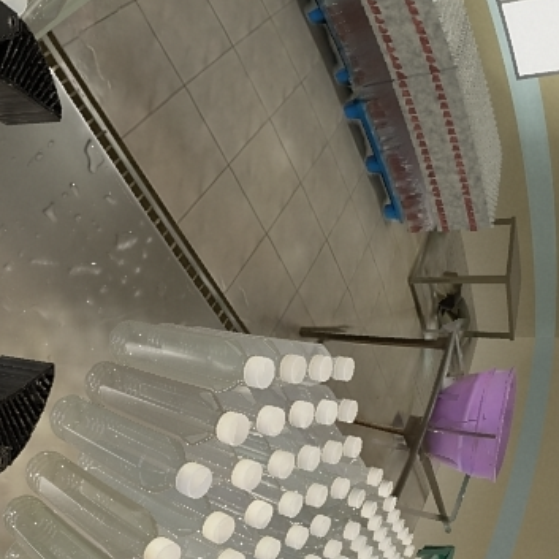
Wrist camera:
[request] How far away does the spot at (x=247, y=372) sit from the point where this was shot?
[reply] 42.5 cm
[request] i need the depth for the clear water bottle at pixel (x=222, y=365)
[reply] 43.6 cm
[request] Quick one: depth of the spot at (x=363, y=550)?
[reply] 71.9 cm
[request] Give the 3D distance separating the clear water bottle at pixel (x=222, y=365) and the spot at (x=34, y=119).
[reply] 32.0 cm
[request] Give me the depth of the spot at (x=34, y=119).
[reply] 15.3 cm
